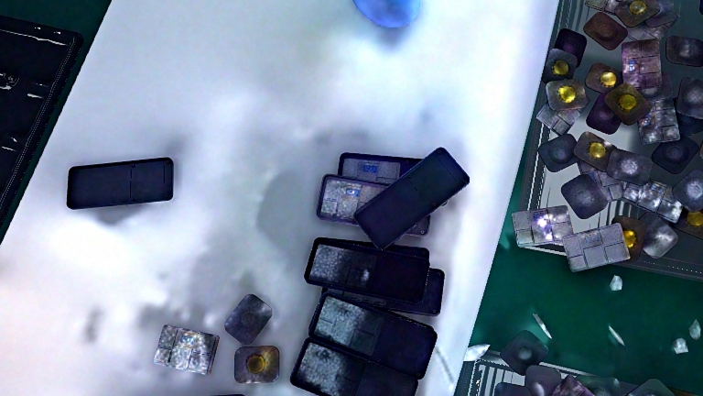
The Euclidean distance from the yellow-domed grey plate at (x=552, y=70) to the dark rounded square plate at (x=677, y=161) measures 7.1 inches.
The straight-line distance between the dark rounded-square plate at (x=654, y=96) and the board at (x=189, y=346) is 24.0 inches.
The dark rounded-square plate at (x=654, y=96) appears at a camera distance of 30.4 inches.
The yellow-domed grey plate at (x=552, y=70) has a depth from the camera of 31.4 inches.
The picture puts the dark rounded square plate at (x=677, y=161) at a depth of 29.6 inches.
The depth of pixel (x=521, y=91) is 29.8 inches.
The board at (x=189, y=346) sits 27.7 inches from the camera.
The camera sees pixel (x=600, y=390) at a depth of 26.9 inches.
